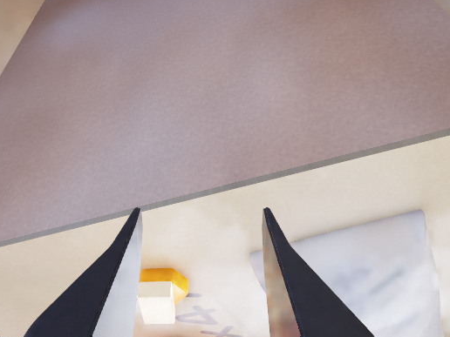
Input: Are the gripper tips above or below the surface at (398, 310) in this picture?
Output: above
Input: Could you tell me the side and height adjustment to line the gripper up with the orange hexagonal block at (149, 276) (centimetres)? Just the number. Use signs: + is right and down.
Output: [-5.2, 15.2]
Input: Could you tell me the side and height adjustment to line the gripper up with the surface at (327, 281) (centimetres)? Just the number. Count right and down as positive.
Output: [9.3, 11.6]
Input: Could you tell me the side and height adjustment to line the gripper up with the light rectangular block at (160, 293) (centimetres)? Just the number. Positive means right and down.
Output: [-4.1, 15.5]
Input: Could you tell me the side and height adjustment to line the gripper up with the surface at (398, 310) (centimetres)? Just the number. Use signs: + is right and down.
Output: [13.7, 11.9]
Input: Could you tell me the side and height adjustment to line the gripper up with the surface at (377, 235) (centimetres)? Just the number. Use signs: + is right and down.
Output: [13.4, 8.9]
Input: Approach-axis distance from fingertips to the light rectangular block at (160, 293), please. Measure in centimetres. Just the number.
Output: 11.1
